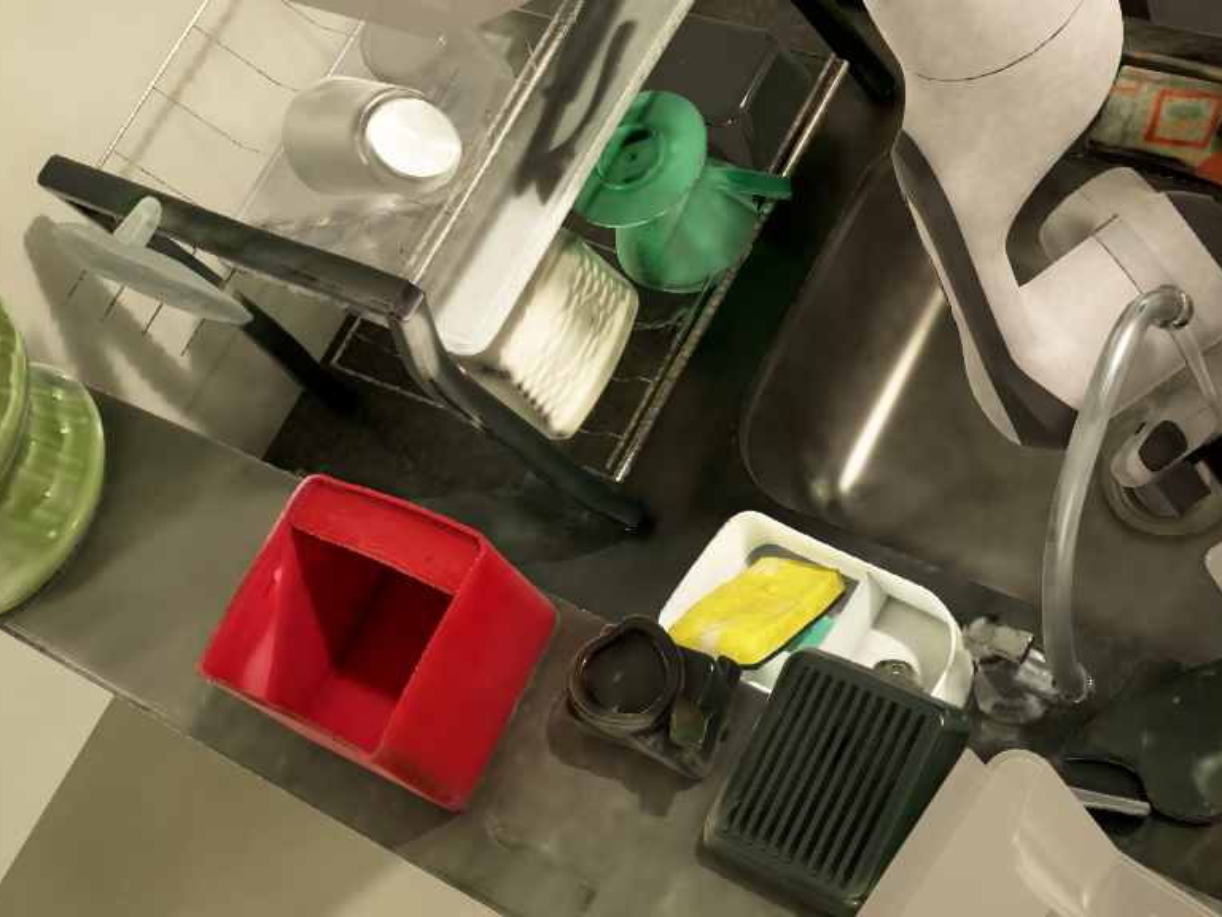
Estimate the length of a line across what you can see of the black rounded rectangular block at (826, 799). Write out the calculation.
Actual size ≈ 10.4 cm
Edge pixels: (782, 891), (887, 676)
Size in pixels = √((887 − 782)² + (891 − 676)²) = 239 px
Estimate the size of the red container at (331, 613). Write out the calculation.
Actual size ≈ 14.2 cm
Edge pixels: (252, 563), (518, 699)
Size in pixels = √((518 − 252)² + (699 − 563)²) = 299 px
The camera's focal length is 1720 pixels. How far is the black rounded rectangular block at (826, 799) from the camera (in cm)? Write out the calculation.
Distance from the camera = focal length × actual size / size in pixels = 1720 × 10.4 / 239 = 74.8 cm
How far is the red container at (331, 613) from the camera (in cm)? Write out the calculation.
Distance from the camera = focal length × actual size / size in pixels = 1720 × 14.2 / 299 = 81.7 cm
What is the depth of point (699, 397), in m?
1.25
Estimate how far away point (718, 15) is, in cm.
139.3
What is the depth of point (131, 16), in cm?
113.9
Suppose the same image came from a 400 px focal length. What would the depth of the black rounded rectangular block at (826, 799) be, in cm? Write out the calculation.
Distance from the camera = focal length × actual size / size in pixels = 400 × 10.4 / 239 = 17.4 cm
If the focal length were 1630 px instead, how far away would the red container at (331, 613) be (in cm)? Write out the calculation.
Distance from the camera = focal length × actual size / size in pixels = 1630 × 14.2 / 299 = 77.4 cm
